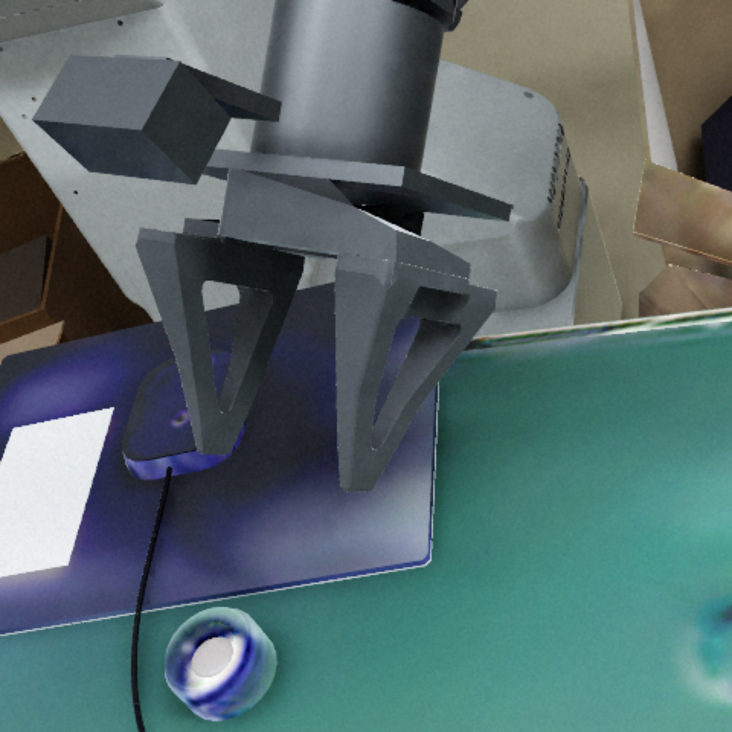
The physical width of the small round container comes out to 4 cm.
